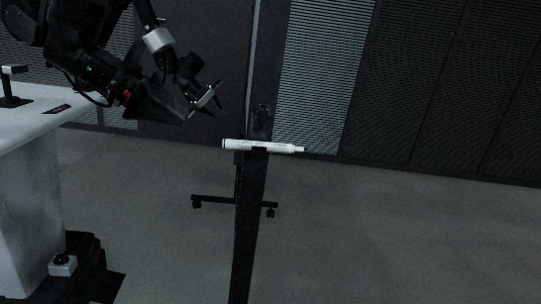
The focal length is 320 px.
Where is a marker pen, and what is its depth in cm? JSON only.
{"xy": [288, 149], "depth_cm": 49.7}
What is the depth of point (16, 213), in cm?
94.6
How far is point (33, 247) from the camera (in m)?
1.050
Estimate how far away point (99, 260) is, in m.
1.377
